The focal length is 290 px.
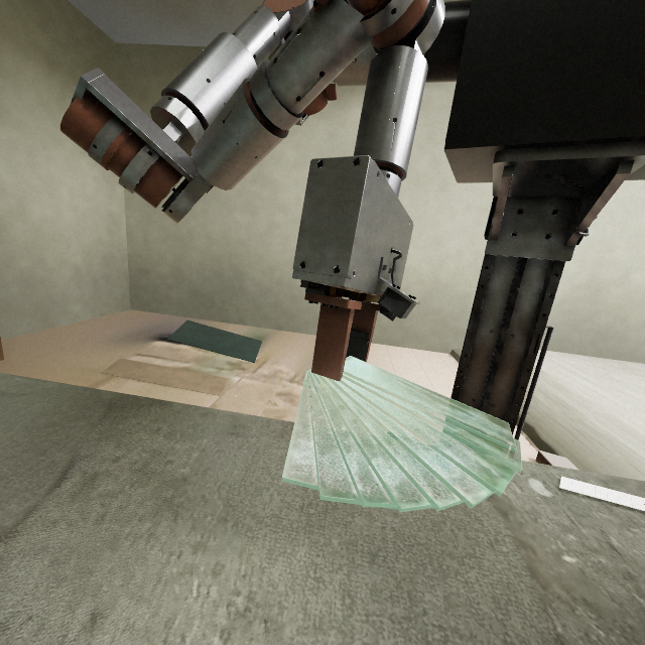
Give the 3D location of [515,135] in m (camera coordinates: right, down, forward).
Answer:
(0.240, -0.233, 0.355)

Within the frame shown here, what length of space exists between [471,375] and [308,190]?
65.5 cm

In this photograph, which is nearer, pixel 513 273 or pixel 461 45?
pixel 461 45

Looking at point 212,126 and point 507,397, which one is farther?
point 507,397

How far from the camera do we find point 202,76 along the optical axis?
358 millimetres

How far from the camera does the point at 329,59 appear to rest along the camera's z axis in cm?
22.9

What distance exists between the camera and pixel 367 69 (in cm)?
46.1

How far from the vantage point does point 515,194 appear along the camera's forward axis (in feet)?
1.71

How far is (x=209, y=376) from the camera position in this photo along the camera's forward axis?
2.03 m

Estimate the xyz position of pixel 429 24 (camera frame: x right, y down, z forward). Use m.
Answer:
(0.082, -0.226, 0.217)

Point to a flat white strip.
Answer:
[566, 481]

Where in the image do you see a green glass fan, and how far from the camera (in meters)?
(463, 458), 0.177 meters

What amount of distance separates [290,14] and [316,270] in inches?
19.56

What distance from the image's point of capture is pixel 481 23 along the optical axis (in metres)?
0.35

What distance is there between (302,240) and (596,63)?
40.1 centimetres

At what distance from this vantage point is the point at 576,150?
340 mm

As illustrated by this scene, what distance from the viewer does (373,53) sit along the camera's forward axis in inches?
17.42

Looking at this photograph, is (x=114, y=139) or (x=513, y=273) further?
(x=513, y=273)

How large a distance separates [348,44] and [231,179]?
6.79 inches
